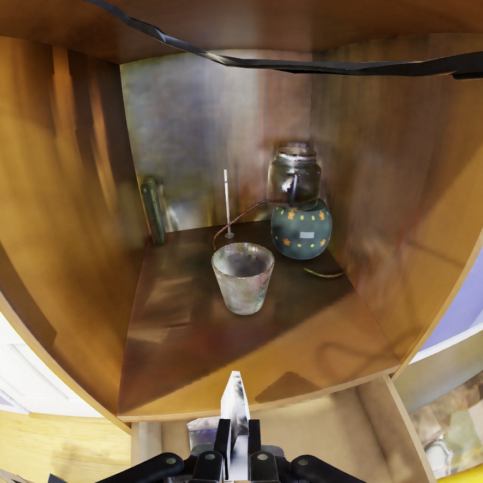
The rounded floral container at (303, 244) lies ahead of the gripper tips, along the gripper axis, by 0.239 m.
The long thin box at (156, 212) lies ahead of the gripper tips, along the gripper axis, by 0.288 m.
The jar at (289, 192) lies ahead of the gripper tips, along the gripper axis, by 0.199 m.
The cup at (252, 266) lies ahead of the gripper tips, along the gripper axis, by 0.202 m.
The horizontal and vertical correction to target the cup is 0.011 m right and 0.117 m up.
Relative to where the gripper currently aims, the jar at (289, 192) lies 0.064 m right and 0.223 m up.
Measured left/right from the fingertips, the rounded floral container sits 0.090 m right.
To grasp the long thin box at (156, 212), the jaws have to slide left.
